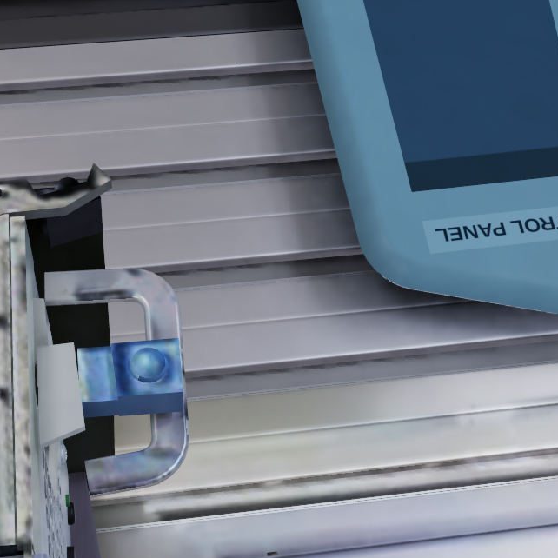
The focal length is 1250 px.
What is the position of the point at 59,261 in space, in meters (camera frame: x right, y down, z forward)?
(-0.045, -0.004, 0.256)

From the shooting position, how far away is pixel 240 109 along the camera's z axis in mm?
454

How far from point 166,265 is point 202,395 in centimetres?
4.7

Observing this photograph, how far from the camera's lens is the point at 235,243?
0.427m

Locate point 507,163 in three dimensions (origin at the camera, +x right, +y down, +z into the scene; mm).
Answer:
(75, -38, 415)

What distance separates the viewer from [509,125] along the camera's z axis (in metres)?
0.423

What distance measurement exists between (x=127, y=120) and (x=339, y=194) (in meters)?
0.080

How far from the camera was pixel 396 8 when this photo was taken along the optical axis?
443 mm

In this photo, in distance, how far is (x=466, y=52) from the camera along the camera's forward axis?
43.6 centimetres

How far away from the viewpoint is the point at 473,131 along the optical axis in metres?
0.420

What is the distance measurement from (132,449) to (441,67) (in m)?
0.167

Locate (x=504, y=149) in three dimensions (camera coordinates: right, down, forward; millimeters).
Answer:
(75, -43, 418)

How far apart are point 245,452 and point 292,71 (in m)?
0.155

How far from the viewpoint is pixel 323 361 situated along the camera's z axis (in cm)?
41.1

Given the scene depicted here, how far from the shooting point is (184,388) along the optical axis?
0.233m

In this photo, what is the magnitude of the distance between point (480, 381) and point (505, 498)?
4.1 centimetres

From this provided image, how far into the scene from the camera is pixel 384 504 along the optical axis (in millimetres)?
387
